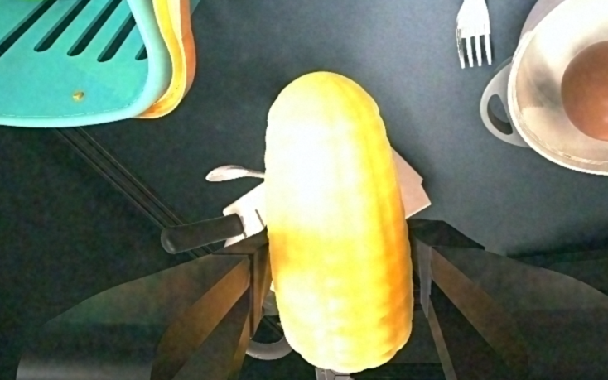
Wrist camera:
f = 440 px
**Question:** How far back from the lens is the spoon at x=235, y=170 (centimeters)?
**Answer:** 32.9

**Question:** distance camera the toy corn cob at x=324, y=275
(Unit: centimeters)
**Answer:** 11.2

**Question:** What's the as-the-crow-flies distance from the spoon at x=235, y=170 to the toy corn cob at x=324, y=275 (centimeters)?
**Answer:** 22.7

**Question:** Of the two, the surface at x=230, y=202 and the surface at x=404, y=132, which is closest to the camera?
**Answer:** surface at x=404, y=132

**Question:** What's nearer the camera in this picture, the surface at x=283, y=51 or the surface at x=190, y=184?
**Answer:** surface at x=283, y=51

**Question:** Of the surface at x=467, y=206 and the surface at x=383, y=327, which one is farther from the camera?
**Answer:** surface at x=467, y=206

